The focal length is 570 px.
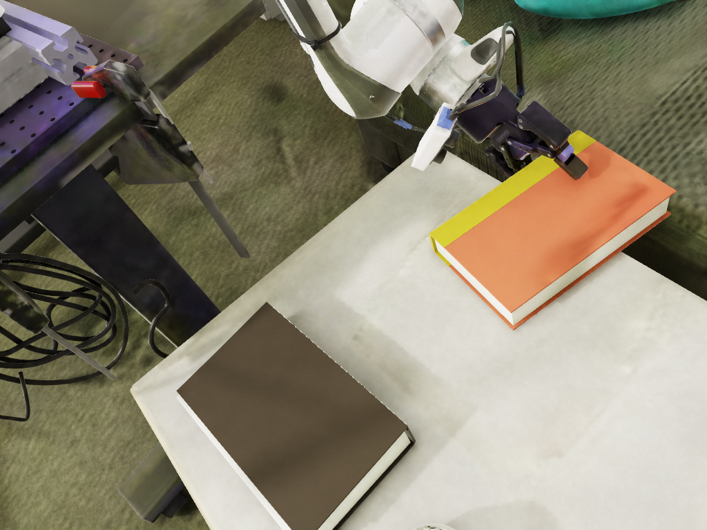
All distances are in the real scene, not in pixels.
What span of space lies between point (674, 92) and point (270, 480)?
0.757 meters

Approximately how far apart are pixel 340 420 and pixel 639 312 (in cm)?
34.7

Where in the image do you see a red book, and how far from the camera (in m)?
(516, 219), 0.689 m

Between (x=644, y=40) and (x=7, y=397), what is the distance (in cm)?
154.1

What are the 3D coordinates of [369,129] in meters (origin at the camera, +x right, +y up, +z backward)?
(0.038, 0.314, -1.322)

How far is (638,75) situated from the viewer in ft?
2.776

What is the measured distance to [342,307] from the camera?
2.412ft

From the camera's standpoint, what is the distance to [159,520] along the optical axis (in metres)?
1.108

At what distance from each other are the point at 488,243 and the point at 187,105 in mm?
1508

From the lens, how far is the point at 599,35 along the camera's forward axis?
0.909 metres

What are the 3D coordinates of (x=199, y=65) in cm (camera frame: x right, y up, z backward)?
(-17.3, 22.5, -64.2)

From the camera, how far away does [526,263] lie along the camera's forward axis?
0.649 m

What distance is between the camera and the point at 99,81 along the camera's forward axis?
583 mm

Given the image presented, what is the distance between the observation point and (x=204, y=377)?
2.208 ft

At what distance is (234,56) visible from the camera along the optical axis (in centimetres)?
200.5

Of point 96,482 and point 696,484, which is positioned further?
point 96,482

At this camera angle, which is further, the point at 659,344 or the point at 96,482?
the point at 96,482

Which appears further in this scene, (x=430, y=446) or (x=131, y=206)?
(x=131, y=206)
